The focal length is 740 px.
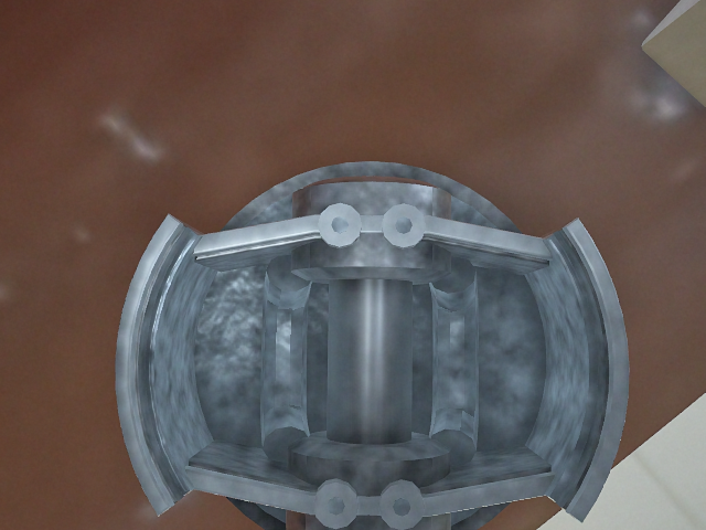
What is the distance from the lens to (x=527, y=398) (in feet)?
0.30

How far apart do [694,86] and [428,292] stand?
0.05 metres

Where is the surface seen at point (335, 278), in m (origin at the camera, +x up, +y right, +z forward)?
(-0.002, -0.002, 0.083)

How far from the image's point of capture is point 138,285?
0.07 meters

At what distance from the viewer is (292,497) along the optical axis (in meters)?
0.08

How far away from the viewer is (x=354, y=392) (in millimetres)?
81

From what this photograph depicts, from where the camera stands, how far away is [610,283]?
7.2 cm

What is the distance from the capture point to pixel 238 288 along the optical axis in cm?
9.4

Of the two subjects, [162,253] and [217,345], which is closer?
[162,253]

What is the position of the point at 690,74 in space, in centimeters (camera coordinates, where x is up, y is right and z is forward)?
(2.7, 4.7, 10.4)

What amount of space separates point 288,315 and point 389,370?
0.01m

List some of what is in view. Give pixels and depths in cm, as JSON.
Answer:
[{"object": "silver metal piston", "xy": [317, 363], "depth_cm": 9.3}]

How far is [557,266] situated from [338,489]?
0.03 meters

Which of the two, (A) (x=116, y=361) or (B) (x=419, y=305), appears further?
(B) (x=419, y=305)

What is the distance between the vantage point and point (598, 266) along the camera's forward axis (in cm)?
7.2

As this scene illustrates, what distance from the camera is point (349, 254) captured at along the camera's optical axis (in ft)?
0.26

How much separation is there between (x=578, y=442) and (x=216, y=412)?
0.04 metres

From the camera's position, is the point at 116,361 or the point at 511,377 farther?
the point at 511,377
